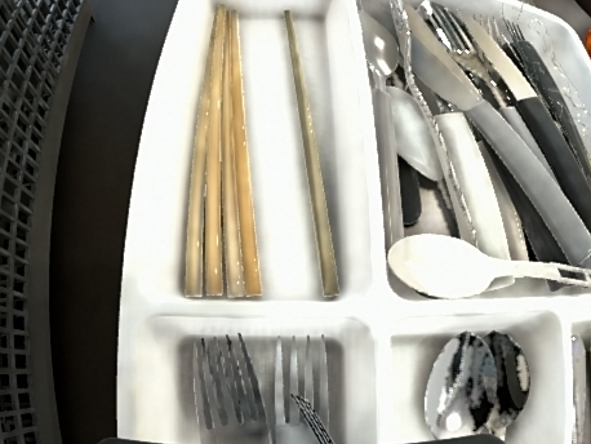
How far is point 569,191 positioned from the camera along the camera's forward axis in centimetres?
17.1

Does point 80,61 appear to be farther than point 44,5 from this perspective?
Yes

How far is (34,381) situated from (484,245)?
8.80 inches

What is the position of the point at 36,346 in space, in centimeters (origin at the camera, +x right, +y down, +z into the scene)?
(-12.2, 5.4, 13.7)

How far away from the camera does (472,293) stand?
0.452 ft

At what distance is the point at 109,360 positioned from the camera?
157mm

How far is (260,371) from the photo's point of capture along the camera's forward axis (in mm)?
158

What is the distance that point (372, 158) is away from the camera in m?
0.15

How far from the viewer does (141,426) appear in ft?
0.37

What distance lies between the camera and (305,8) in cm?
23.5

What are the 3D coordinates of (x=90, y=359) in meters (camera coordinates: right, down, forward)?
(-0.104, 0.066, 0.157)

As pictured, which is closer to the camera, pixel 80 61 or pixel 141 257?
pixel 141 257

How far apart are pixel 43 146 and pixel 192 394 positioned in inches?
6.04

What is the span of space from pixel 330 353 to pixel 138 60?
22.3 cm

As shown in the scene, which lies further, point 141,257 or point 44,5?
point 44,5

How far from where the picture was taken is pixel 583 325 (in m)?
0.17

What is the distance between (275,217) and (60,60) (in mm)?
176

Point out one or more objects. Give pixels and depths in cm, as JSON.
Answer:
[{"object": "chopstick", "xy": [327, 252], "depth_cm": 17.1}, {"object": "plastic spoon", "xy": [460, 265], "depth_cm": 15.4}, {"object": "fork", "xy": [301, 443], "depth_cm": 14.4}]
